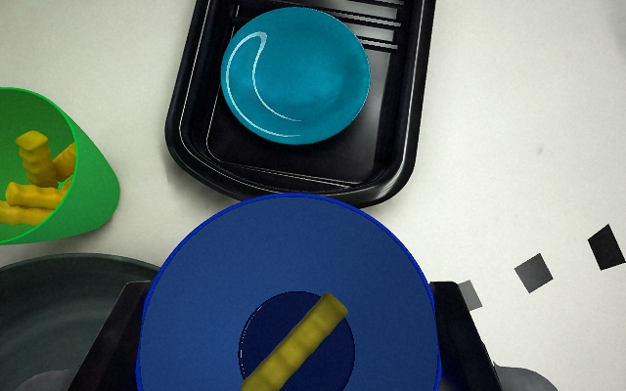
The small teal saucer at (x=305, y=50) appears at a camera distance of two hundred ninety-six millimetres.
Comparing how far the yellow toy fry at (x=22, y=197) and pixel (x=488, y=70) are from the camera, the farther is pixel (x=488, y=70).
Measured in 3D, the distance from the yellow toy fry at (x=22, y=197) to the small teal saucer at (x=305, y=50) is one hundred ninety-four millimetres.
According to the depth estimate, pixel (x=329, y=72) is two hundred ninety-three millimetres from the camera.
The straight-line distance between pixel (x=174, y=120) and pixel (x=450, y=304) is two hundred seven millimetres.
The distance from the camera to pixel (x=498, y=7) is three hundred eleven millimetres.
